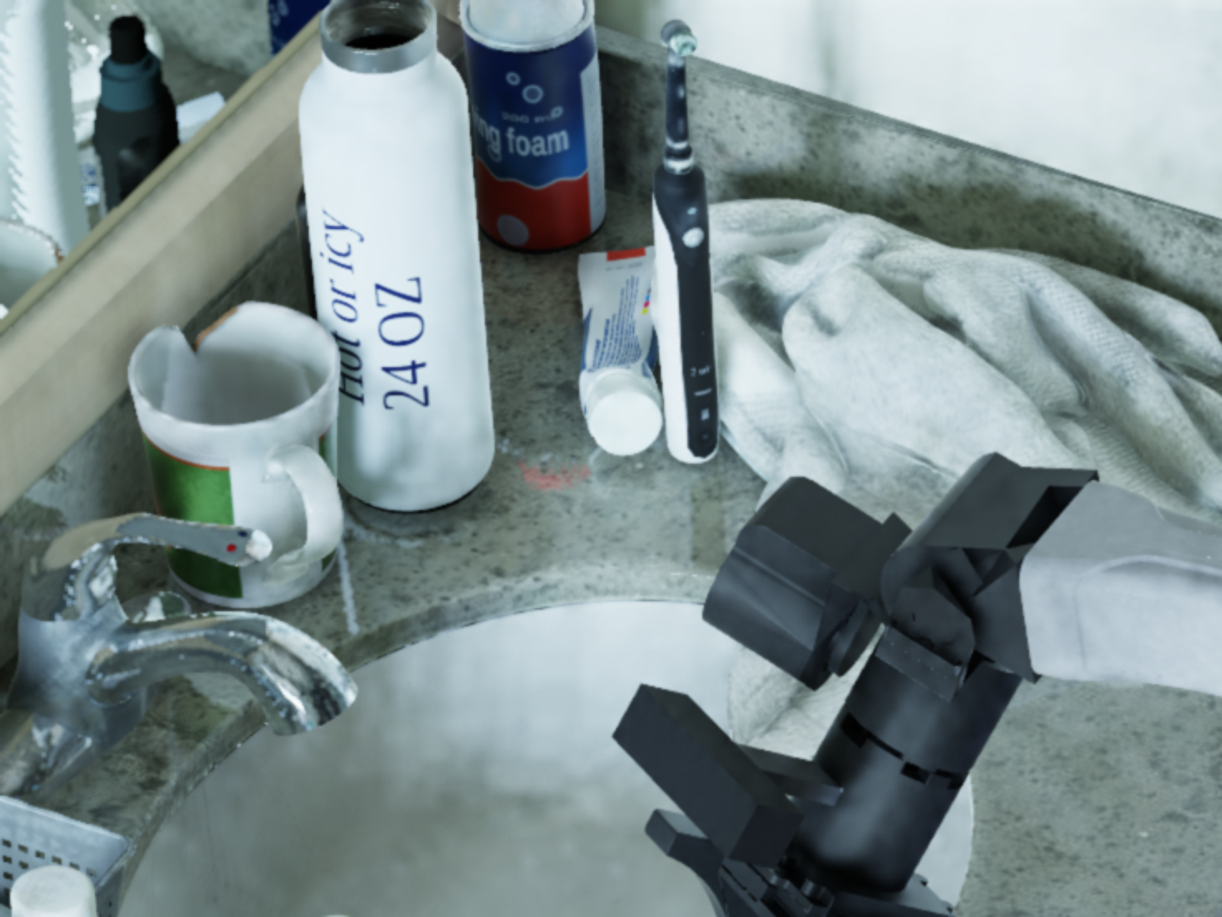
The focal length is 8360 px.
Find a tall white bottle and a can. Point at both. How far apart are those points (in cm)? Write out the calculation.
Tall white bottle: pixel (415, 156), depth ≈ 361.9 cm
Can: pixel (523, 135), depth ≈ 386.2 cm
Gap across the image ≈ 4.0 cm
Depth gap = 386.2 - 361.9 = 24.3 cm
Straight-line distance = √(gap across the image² + depth gap²) = √(4.0² + 24.3²) = 24.6 cm
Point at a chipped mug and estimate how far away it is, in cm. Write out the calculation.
Position in the image: (263, 416)
Edge pixels: (223, 315), (283, 602)
Apparent size = √((283 - 223)² + (602 - 315)²) = 293 px
Real size ≈ 13.0 cm
Distance = focal length × real size / apparent size = 8360 × 13.0 / 293 = 370.9 cm
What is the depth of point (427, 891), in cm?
376.3
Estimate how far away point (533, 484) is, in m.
3.774
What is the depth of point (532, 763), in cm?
377.7
